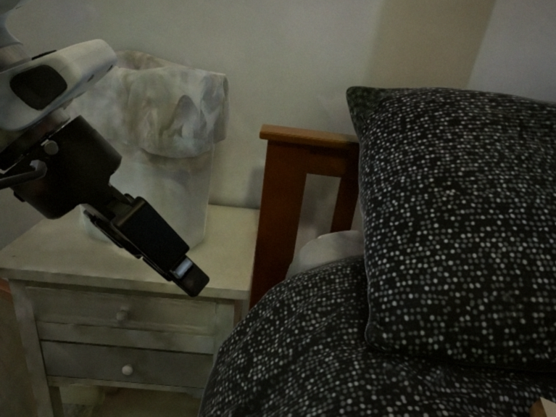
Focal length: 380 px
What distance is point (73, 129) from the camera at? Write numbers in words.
Two hundred seventy-three millimetres
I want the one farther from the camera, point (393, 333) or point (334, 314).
Point (334, 314)
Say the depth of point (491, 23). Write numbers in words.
Six hundred ninety-seven millimetres
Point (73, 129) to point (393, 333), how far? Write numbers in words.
Three hundred forty millimetres
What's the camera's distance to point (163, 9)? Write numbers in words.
Six hundred ninety-five millimetres
